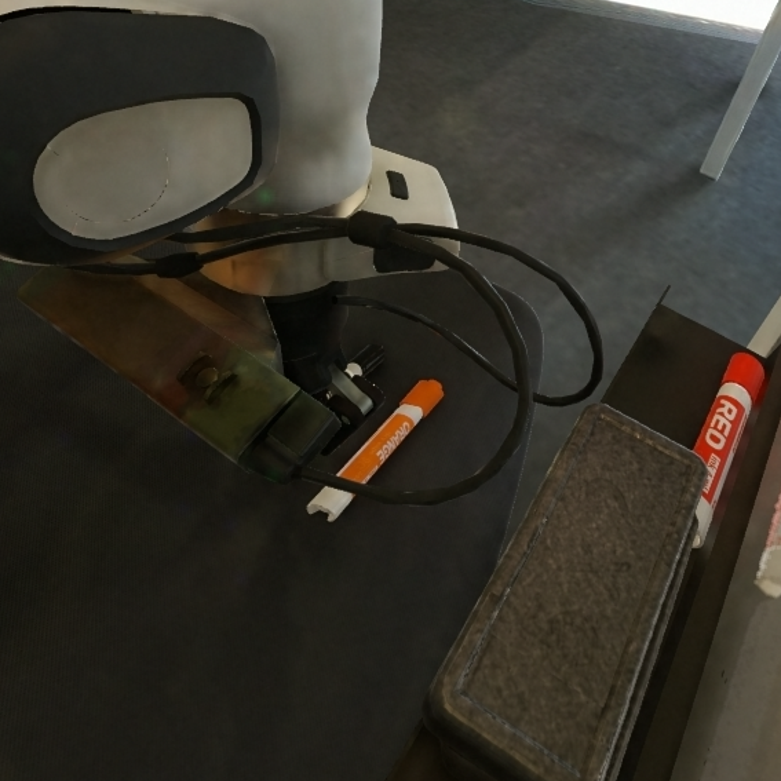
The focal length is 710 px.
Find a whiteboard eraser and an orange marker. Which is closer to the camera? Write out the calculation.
Whiteboard eraser: pixel (604, 533), depth ~ 23.8 cm
Orange marker: pixel (368, 459), depth ~ 46.9 cm
Compare the depths: 23.8 < 46.9
Closer to the camera: whiteboard eraser
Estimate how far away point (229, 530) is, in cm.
43.8
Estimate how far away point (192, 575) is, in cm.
41.4
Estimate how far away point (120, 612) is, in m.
0.391
